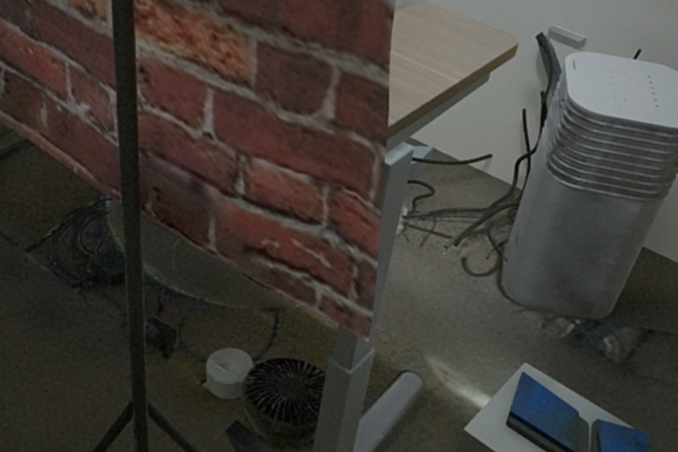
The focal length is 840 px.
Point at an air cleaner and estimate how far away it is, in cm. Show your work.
Pixel: (572, 203)
Edge pixels: (560, 312), (637, 60)
Span in pixels = √((637 − 560)² + (312 − 60)²) = 264 px
True span ≈ 65.2 cm
Depth = focal length × true span / span in pixels = 840 × 65.2 / 264 = 207.5 cm
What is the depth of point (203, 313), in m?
2.052
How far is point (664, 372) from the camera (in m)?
2.040
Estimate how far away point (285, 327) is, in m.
2.038
